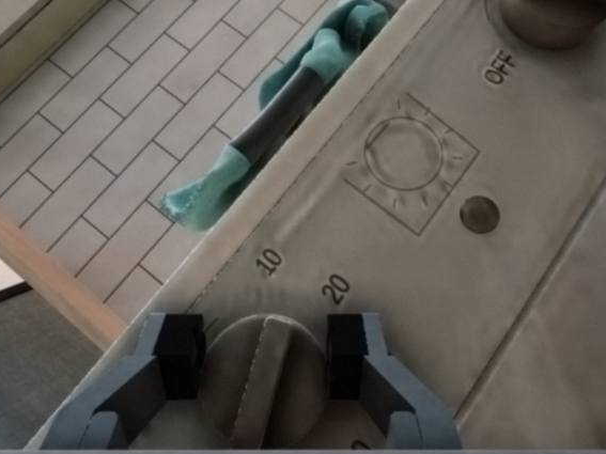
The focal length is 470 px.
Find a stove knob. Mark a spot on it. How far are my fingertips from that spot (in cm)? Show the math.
Where the fingertips would meet: pixel (265, 326), depth ≈ 14.0 cm
Stove knob: pixel (279, 357), depth ≈ 12.4 cm
Forward = object depth − fingertip depth = 12.4 − 14.0 = -1.6 cm
Right of the fingertips ≈ 0.5 cm
Down from the fingertips ≈ 0.4 cm
Straight-line distance = √(forward² + right² + down²) = √((-1.6)² + 0.5² + 0.4²) = 1.7 cm
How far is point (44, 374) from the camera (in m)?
0.46
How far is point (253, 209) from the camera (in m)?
0.16
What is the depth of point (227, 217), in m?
0.16
